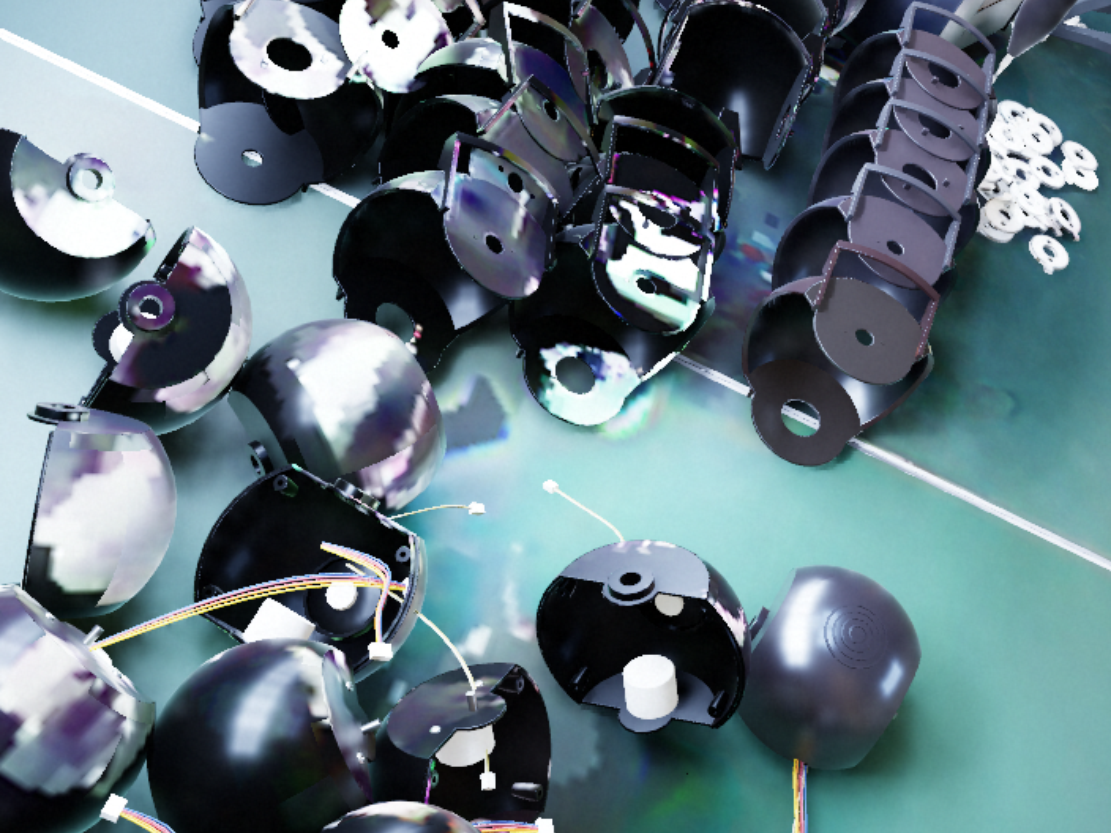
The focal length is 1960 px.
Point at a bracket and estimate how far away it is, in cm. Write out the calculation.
Pixel: (643, 322)
Opposite edges: (527, 384), (693, 217)
Apparent size = sqrt((693 - 527)**2 + (384 - 217)**2) = 235 px
Actual size ~ 11.2 cm
Distance from the camera = focal length * actual size / apparent size = 1960 * 11.2 / 235 = 93.4 cm
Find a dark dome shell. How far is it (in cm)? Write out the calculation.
Pixel: (800, 702)
Opposite edges: (782, 756), (865, 575)
Apparent size = sqrt((865 - 782)**2 + (756 - 575)**2) = 199 px
Actual size ~ 8.8 cm
Distance from the camera = focal length * actual size / apparent size = 1960 * 8.8 / 199 = 86.7 cm
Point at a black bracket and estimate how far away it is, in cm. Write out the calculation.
Pixel: (818, 363)
Opposite edges: (751, 417), (923, 278)
Apparent size = sqrt((923 - 751)**2 + (417 - 278)**2) = 221 px
Actual size ~ 11.3 cm
Distance from the camera = focal length * actual size / apparent size = 1960 * 11.3 / 221 = 100.2 cm
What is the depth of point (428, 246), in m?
0.931
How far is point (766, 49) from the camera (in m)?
1.115
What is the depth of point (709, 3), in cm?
107.0
